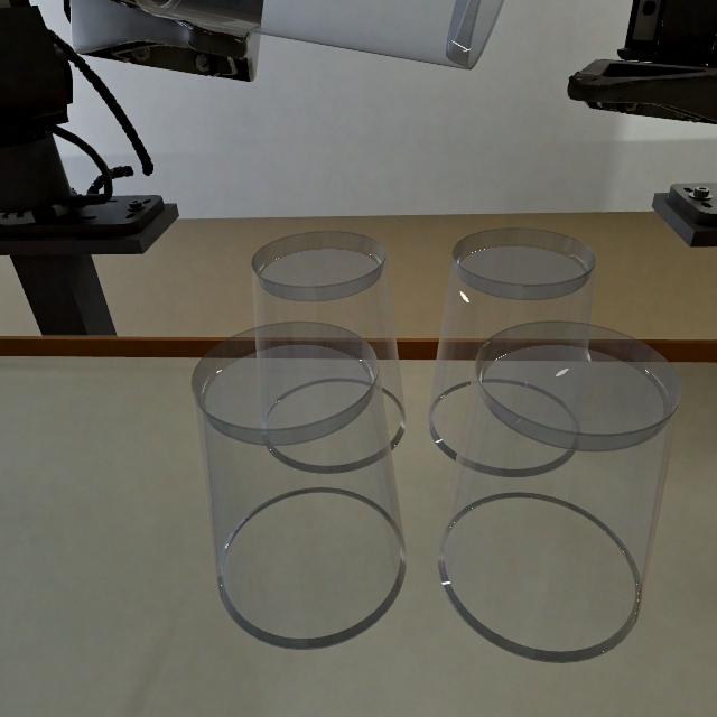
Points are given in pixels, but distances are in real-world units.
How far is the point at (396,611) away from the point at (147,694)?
8.0 cm.
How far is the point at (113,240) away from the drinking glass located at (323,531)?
37.1 cm.
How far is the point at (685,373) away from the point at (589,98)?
16.2 cm.
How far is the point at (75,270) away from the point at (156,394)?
27.1 cm.
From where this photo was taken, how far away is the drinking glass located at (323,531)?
16.0 cm.
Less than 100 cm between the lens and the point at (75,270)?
Yes.
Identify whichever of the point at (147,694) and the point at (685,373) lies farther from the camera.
The point at (685,373).
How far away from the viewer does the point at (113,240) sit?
45.2 cm.
